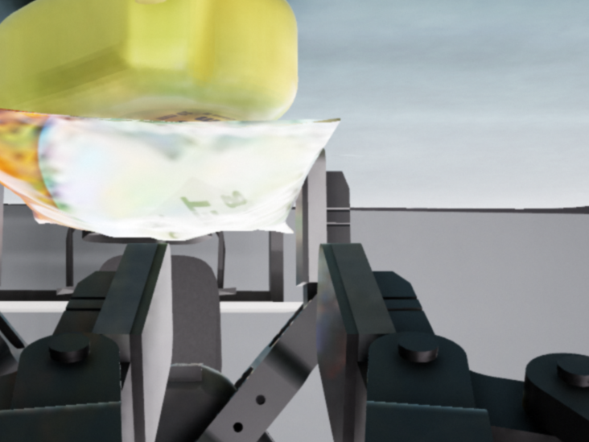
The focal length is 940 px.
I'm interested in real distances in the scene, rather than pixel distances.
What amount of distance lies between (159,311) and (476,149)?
356 millimetres

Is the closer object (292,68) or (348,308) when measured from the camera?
(348,308)

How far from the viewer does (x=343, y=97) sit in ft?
1.210

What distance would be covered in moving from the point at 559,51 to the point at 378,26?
0.068 m

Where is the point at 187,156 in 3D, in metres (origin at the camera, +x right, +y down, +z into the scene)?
(-0.025, -0.015, 0.220)

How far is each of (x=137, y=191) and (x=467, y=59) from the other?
14.0cm

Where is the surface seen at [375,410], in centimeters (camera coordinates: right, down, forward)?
(0.8, 1.9, 9.4)

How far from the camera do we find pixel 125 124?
208 mm

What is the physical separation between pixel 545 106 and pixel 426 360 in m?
0.294

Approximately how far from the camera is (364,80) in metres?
0.346

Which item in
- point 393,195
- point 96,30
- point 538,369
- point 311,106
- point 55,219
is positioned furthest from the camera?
point 393,195

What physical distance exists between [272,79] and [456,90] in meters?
0.143

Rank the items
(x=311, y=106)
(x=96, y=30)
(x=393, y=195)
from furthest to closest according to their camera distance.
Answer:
(x=393, y=195), (x=311, y=106), (x=96, y=30)

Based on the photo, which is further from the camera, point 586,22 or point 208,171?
point 586,22

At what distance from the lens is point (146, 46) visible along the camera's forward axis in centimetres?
21.5

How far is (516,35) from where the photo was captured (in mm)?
295

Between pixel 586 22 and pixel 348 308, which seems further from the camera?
pixel 586 22

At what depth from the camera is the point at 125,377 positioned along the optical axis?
11.9cm

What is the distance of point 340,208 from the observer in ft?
0.852

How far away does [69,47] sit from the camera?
0.761ft

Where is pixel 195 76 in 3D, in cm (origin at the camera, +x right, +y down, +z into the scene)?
(-2.3, -3.4, 22.0)

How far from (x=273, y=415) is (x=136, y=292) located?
116mm

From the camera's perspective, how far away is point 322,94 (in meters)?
0.365
